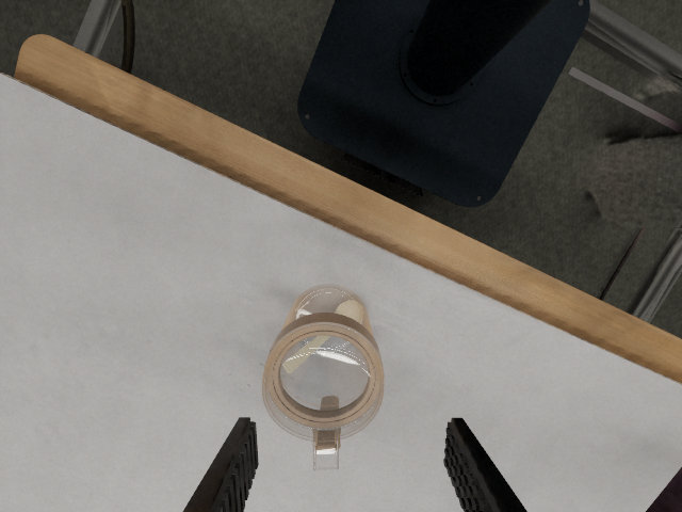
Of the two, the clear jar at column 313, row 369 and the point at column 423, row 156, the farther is the point at column 423, row 156.
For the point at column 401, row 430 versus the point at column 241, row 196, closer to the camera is the point at column 241, row 196.
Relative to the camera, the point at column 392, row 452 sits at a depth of 11.9 inches.
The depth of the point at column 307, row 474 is 12.0 inches.
